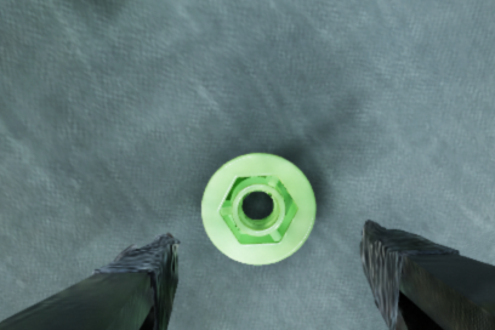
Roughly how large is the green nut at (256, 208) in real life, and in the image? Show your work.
Actual size ≈ 3.4 cm
Opposite edges: (201, 208), (315, 208)
Size in the image = 315 - 201 = 114 px
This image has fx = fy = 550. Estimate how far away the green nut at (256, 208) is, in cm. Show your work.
Depth = focal length × actual size / size in the image = 550 × 3.4 / 114 = 16.4 cm
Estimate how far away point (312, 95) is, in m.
0.17
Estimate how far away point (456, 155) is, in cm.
17.6
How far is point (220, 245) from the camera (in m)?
0.17
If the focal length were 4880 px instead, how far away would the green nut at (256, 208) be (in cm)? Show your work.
Depth = focal length × actual size / size in the image = 4880 × 3.4 / 114 = 145.5 cm
